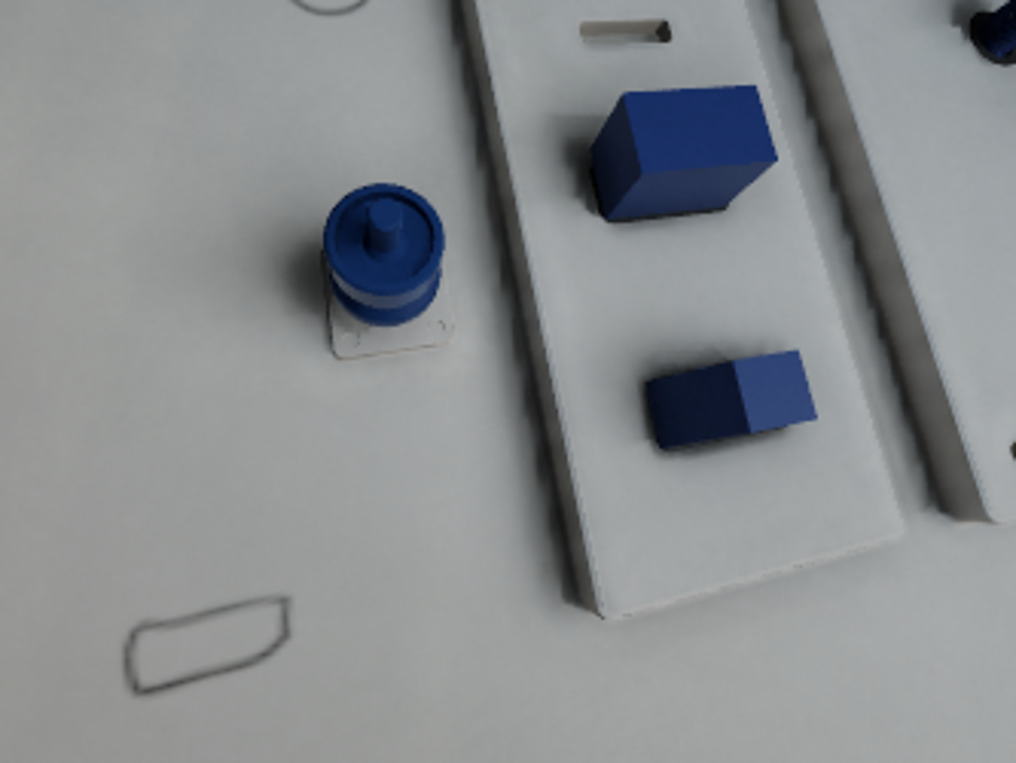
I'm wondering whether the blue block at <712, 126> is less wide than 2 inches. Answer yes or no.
yes
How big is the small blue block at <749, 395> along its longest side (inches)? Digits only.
0.9
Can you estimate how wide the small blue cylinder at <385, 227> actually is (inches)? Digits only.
0.5
